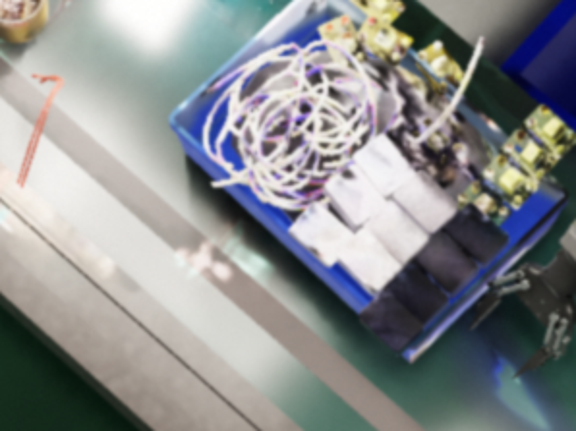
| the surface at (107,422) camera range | 17.2ft. |
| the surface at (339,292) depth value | 14.9ft. |
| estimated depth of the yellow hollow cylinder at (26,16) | 15.3ft. |
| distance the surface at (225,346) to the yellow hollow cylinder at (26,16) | 1.6ft. |
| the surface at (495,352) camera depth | 14.8ft. |
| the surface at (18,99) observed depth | 15.2ft. |
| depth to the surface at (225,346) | 14.9ft. |
